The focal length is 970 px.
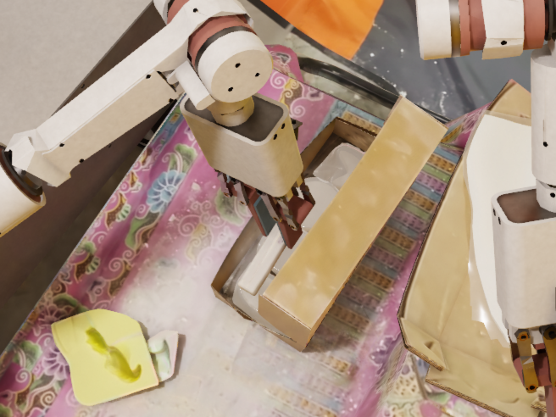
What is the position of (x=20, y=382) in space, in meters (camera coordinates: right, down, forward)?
(-0.250, 0.169, 0.950)

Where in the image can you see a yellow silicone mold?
(106, 361)

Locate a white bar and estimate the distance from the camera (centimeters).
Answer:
(263,262), 92.1 centimeters

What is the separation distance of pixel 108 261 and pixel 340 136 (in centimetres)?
27.4

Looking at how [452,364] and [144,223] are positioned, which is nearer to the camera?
[452,364]

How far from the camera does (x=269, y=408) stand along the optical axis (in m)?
0.937

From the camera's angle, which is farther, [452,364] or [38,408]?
[38,408]

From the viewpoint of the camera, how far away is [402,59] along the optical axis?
1288 mm

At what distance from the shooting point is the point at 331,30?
1.304 meters

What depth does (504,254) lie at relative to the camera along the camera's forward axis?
60.4cm

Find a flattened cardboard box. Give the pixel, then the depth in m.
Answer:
(441, 321), 0.853 m

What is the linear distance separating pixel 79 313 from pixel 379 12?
604 mm

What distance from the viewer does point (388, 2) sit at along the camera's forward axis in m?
1.317

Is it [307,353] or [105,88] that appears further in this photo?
[307,353]

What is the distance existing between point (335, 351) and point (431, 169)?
219 mm

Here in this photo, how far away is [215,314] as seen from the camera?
970 millimetres

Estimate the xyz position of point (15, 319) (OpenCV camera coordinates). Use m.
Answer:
(-0.314, 0.133, 1.169)

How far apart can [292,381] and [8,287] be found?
0.975ft

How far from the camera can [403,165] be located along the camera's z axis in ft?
2.805

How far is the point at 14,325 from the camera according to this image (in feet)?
3.828
